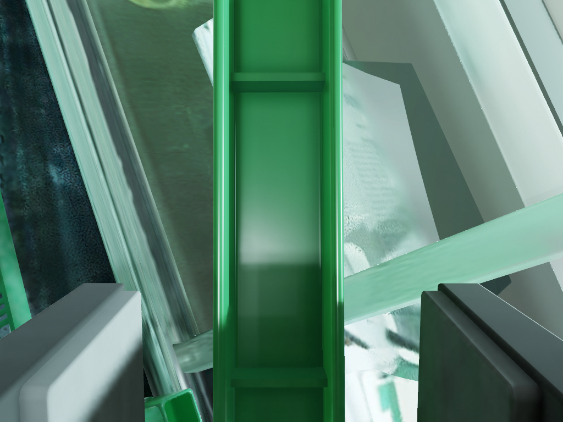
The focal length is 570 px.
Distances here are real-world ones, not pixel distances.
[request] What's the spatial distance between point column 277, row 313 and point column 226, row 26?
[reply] Approximately 5.4 centimetres.
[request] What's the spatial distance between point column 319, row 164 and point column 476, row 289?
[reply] Approximately 3.9 centimetres.
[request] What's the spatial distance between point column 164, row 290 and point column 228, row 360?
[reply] Approximately 26.8 centimetres.
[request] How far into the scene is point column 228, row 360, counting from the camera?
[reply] The camera is 9.6 centimetres from point column 228, row 360.
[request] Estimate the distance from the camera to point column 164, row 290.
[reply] The depth is 35.5 centimetres.
